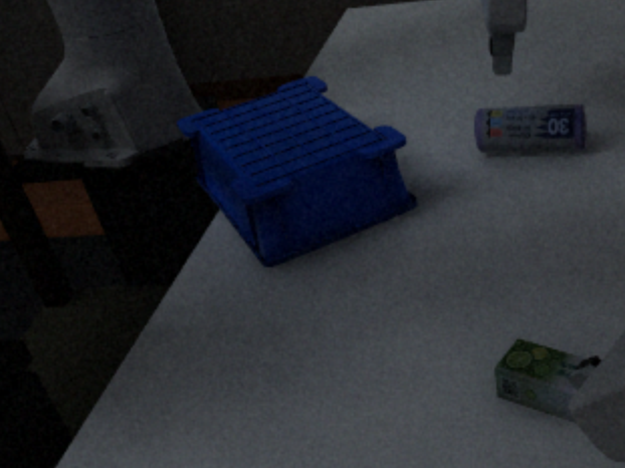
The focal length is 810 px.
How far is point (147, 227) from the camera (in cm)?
102.0
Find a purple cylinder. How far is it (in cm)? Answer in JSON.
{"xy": [535, 121], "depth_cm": 82.3}
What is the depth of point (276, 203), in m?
0.722
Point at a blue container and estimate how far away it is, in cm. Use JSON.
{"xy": [262, 151], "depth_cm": 77.8}
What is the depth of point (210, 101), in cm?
106.1
